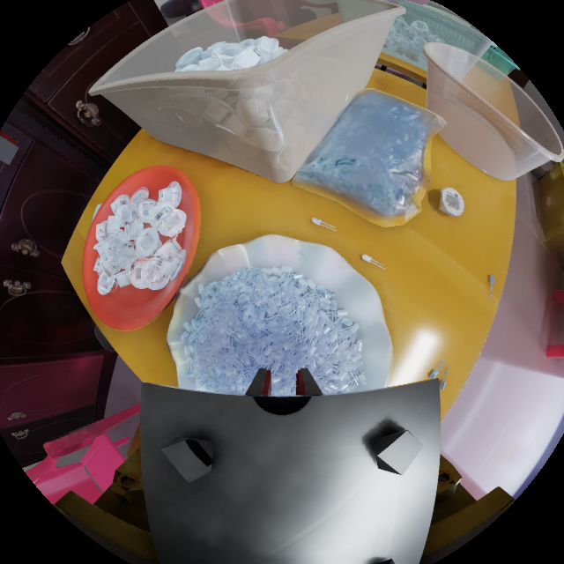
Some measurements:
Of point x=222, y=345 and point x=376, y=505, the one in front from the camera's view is point x=376, y=505.
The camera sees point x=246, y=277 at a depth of 19 centimeters.
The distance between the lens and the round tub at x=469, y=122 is 13 centimeters.
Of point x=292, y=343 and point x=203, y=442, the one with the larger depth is point x=292, y=343.
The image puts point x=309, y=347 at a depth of 16 centimeters.
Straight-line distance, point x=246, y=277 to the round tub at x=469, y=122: 30 centimeters.
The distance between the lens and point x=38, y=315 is 35 centimeters.
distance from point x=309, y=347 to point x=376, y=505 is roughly 15 centimeters
